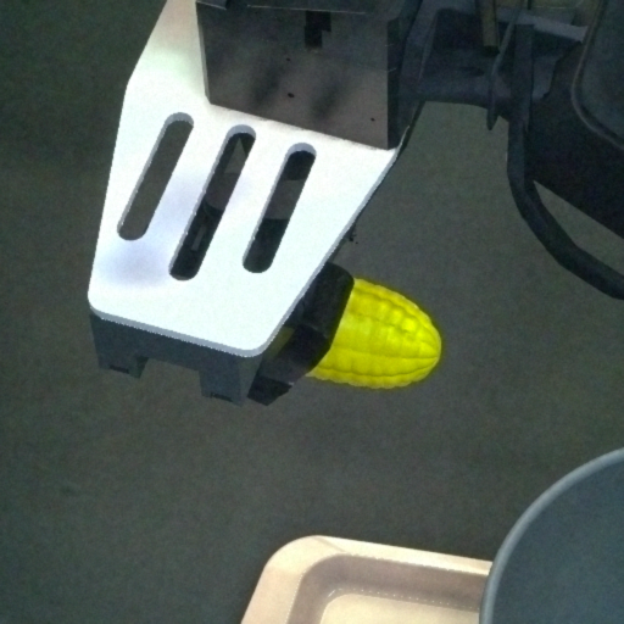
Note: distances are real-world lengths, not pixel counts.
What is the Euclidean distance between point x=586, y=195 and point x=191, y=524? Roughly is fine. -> 32 cm
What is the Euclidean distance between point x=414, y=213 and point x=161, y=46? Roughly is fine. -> 32 cm
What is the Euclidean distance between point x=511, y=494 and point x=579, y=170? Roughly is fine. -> 31 cm
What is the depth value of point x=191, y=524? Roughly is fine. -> 81 cm
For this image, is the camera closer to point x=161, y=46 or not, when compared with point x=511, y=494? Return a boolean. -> true
